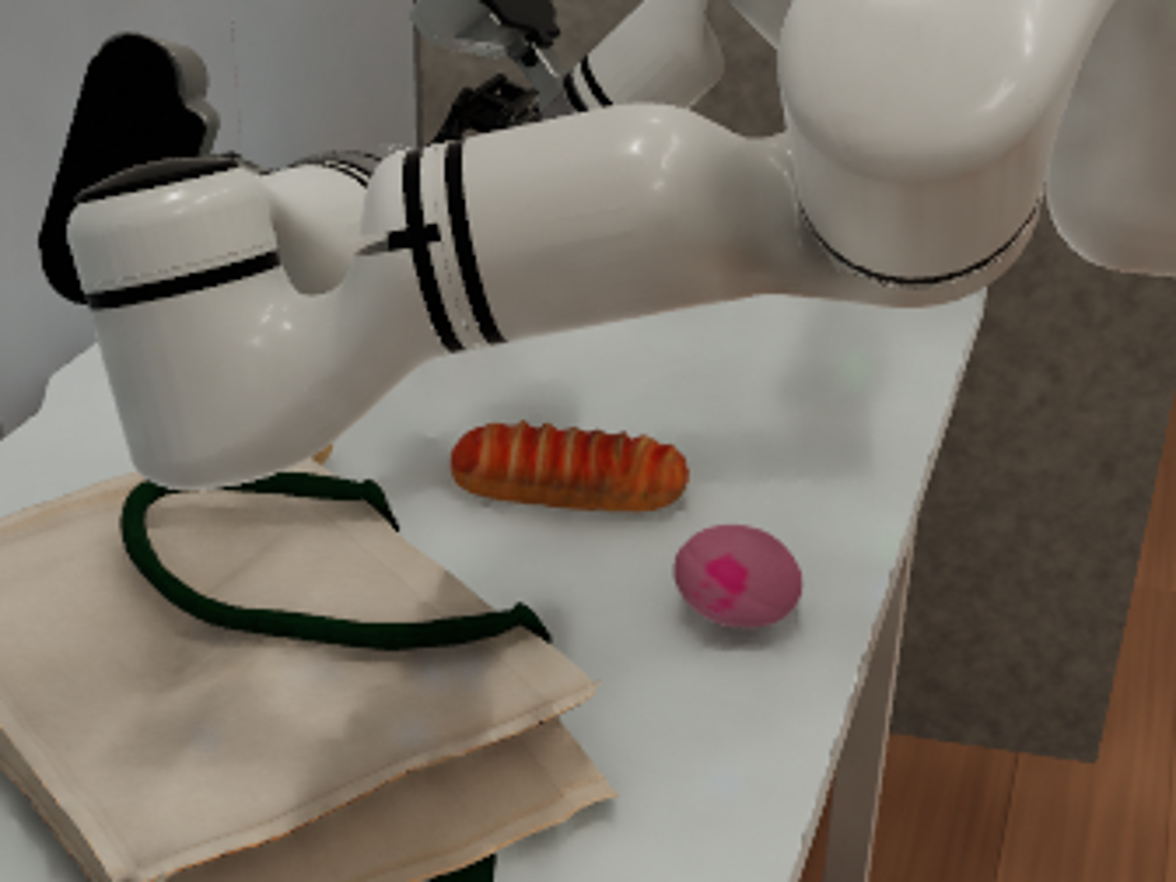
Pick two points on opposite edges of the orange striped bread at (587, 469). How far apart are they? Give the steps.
Actual span: about 14.6 cm
Opposite edges: (451, 455), (689, 480)
Span in the image = sqrt((689 - 451)^2 + (480 - 455)^2) = 239 px
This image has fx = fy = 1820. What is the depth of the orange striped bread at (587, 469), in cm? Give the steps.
Depth = focal length * actual span / span in the image = 1820 * 14.6 / 239 = 111.2 cm
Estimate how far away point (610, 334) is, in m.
1.34
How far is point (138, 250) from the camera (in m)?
0.49
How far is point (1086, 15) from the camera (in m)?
0.44
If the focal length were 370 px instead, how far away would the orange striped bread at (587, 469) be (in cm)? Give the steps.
Depth = focal length * actual span / span in the image = 370 * 14.6 / 239 = 22.6 cm
